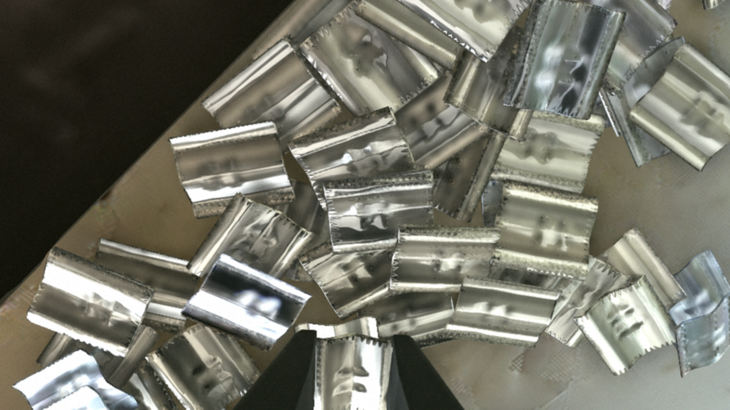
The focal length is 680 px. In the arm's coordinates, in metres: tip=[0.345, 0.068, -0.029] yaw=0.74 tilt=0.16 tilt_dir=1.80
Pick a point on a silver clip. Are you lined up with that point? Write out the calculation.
Silver clip: at (682, 123)
Where the gripper would land: (350, 331)
Offset right in the image ≈ 0.053 m
Offset up in the image ≈ 0.042 m
Image right, in the arm's axes = (cos(yaw), sin(yaw)) = (cos(0.74), sin(0.74)) = (0.738, 0.674)
Image up, in the arm's axes = (-sin(yaw), cos(yaw)) = (-0.674, 0.738)
Move = offset right * image right + offset up * image up = 0.053 * (0.738, 0.674) + 0.042 * (-0.674, 0.738) = (0.011, 0.067) m
Goal = tip + move = (0.345, 0.068) + (0.011, 0.067) = (0.356, 0.135) m
Distance to move = sqrt(0.011^2 + 0.067^2) = 0.068 m
Lined up (within 0.02 m)? 0.068 >= 0.02, so no
